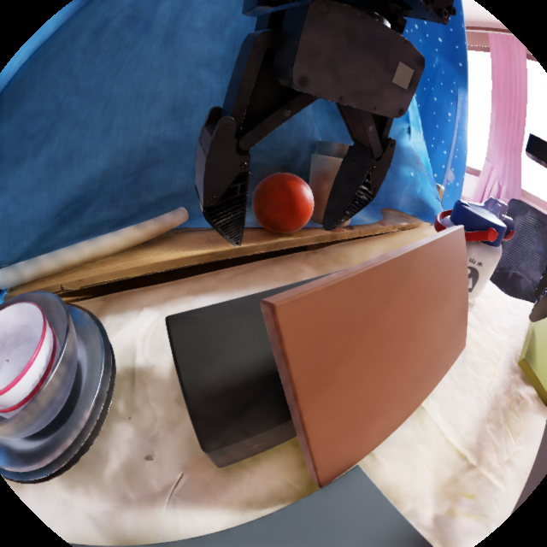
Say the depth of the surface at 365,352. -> Approx. 10cm
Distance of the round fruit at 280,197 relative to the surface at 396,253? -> Approx. 14cm
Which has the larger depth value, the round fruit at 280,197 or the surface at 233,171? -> The round fruit at 280,197
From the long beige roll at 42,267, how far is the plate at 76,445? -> Approx. 16cm
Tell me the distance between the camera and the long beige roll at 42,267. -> Approx. 14cm
